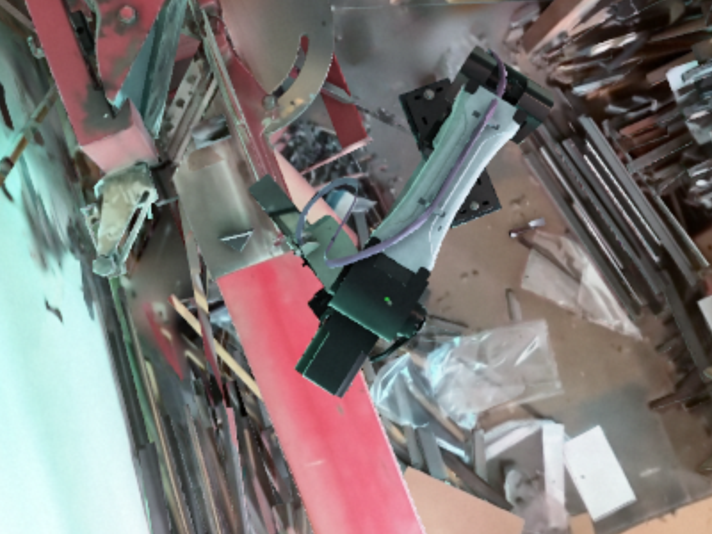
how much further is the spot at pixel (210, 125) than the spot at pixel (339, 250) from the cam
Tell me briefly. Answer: 1 foot farther.
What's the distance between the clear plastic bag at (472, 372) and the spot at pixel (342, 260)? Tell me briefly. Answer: They're about 5 feet apart.
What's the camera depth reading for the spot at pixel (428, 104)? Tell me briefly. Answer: 4 feet.
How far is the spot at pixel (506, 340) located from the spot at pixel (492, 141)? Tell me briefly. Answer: Approximately 5 feet.
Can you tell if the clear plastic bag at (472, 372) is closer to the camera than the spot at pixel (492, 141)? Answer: no
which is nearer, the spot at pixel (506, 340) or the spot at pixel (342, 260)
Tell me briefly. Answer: the spot at pixel (342, 260)
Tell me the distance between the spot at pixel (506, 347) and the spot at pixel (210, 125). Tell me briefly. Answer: The distance is about 4 feet.
